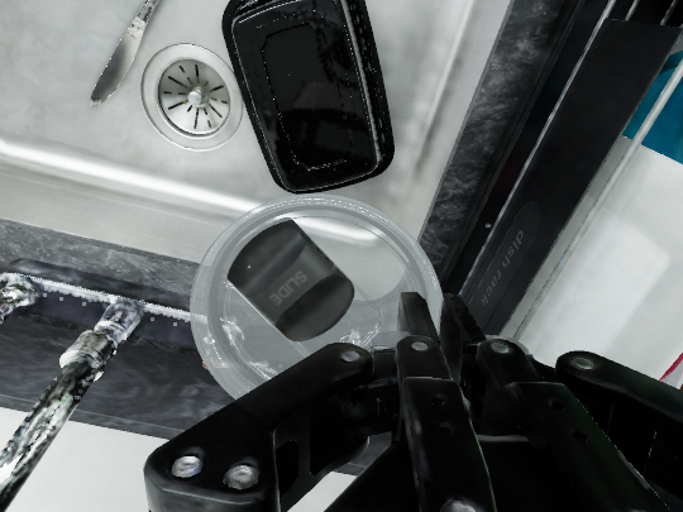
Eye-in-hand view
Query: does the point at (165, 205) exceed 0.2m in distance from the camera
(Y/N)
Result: Y
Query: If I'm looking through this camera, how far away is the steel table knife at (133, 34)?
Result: approx. 0.507m
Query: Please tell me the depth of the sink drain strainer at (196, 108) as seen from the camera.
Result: approx. 0.571m
